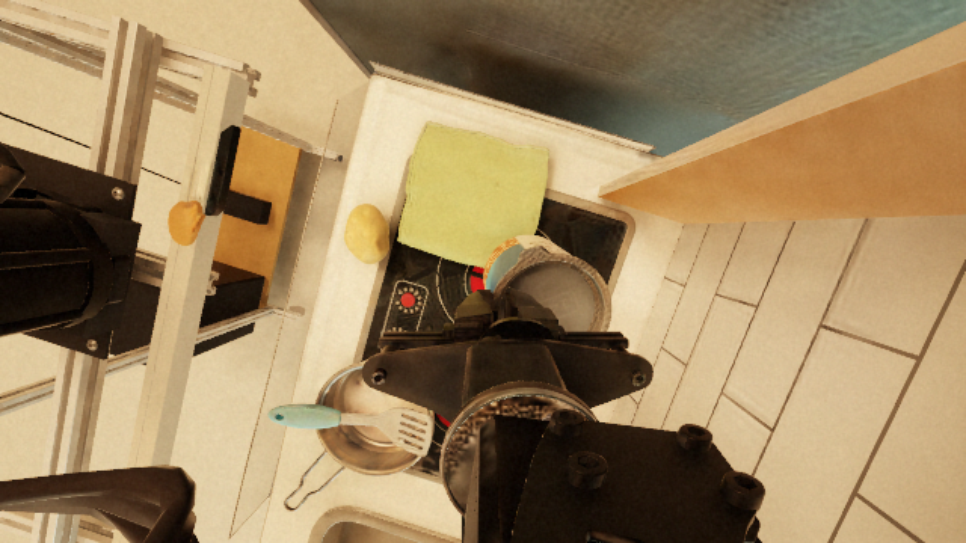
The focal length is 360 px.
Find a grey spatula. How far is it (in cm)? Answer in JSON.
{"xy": [290, 414], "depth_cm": 27.8}
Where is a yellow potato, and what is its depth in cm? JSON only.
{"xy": [370, 246], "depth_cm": 27.8}
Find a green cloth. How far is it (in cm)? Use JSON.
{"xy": [488, 195], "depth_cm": 28.7}
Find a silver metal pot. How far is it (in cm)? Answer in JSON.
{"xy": [369, 441], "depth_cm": 32.4}
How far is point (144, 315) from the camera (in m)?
0.685
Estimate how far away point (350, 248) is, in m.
0.281
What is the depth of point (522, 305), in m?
0.159
